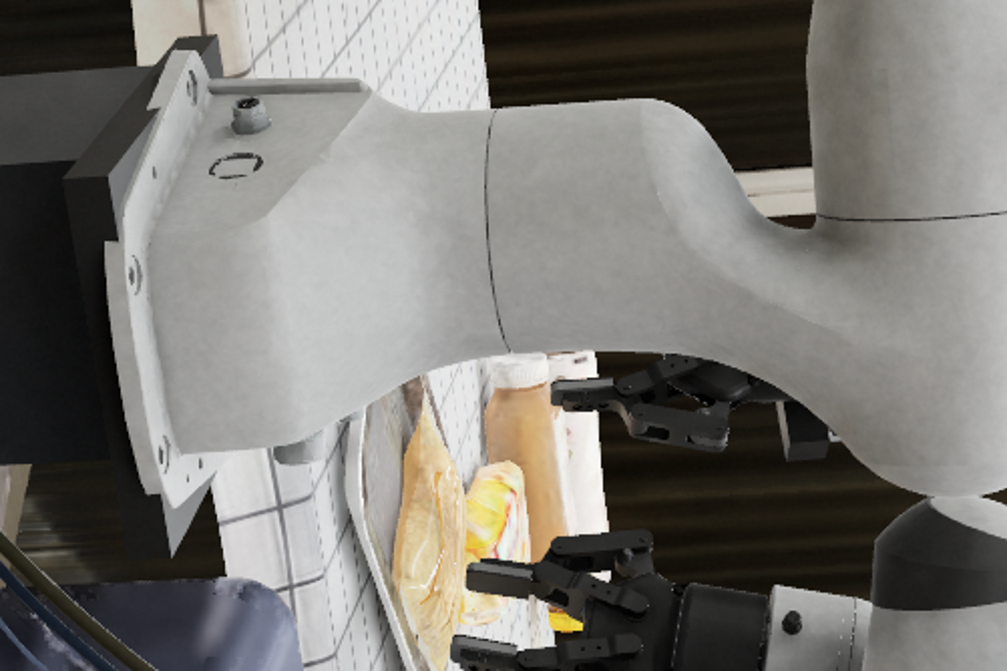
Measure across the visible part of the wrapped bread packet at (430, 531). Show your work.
True span ≈ 13.8 cm
Endpoints: (422, 654), (438, 430)
Span in the image = √((438 - 422)² + (654 - 430)²) = 225 px
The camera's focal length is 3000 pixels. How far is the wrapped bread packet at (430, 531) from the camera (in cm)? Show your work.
Distance = focal length · true span / span in the image = 3000 · 13.8 / 225 = 184.0 cm
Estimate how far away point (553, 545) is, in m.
1.723
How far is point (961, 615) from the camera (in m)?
1.543
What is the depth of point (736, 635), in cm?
166.2
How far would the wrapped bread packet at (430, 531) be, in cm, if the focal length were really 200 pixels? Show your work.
Distance = focal length · true span / span in the image = 200 · 13.8 / 225 = 12.3 cm
